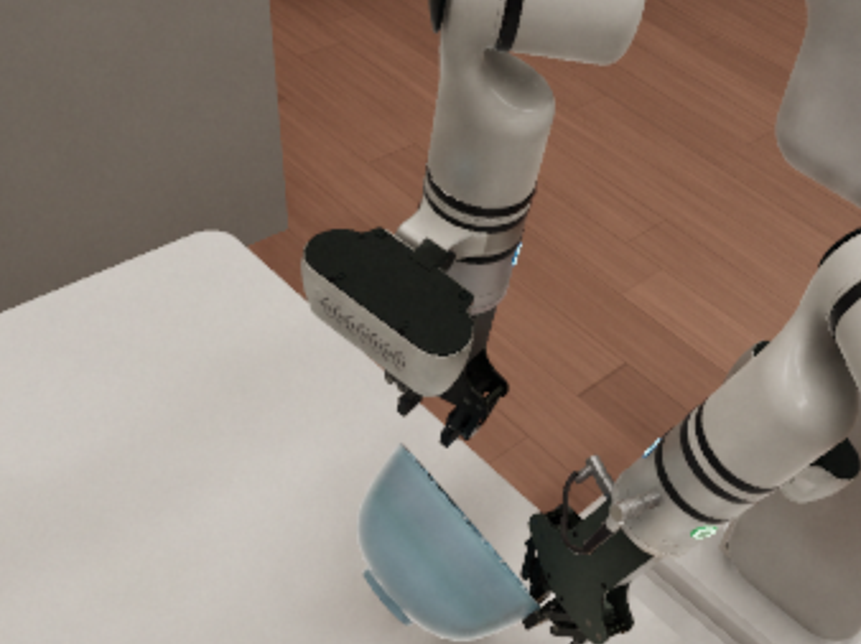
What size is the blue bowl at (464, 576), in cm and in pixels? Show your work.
Physical size ≈ 12.1 cm
Opposite edges: (367, 491), (488, 635)
Size in the image = √((488 - 367)² + (635 - 491)²) = 188 px
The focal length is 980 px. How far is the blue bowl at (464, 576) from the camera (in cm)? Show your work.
Distance from the camera = focal length × physical size / size in the image = 980 × 12.1 / 188 = 63.1 cm
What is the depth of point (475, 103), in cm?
44.4
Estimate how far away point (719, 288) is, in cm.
225.4
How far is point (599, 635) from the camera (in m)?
0.585
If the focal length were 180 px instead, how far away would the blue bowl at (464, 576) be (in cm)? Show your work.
Distance from the camera = focal length × physical size / size in the image = 180 × 12.1 / 188 = 11.6 cm
